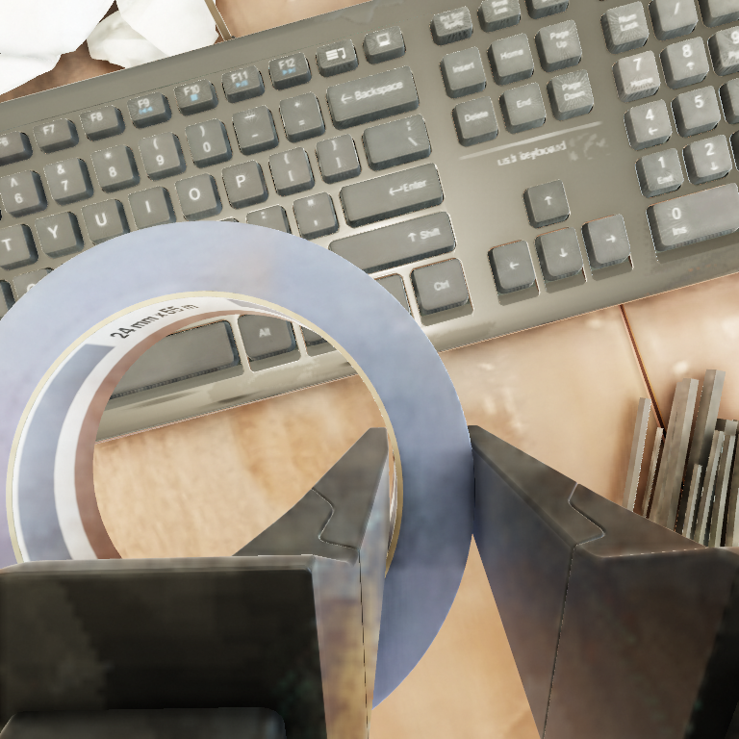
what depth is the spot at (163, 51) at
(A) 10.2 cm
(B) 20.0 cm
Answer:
B
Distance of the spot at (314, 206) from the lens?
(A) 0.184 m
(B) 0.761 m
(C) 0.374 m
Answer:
A
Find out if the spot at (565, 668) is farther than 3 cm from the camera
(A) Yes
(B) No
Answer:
A
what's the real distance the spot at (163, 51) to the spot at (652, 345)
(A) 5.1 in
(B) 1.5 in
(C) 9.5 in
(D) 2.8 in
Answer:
C
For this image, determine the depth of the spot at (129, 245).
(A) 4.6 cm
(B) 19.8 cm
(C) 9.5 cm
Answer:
C
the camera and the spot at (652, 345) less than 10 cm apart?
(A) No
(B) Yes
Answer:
A
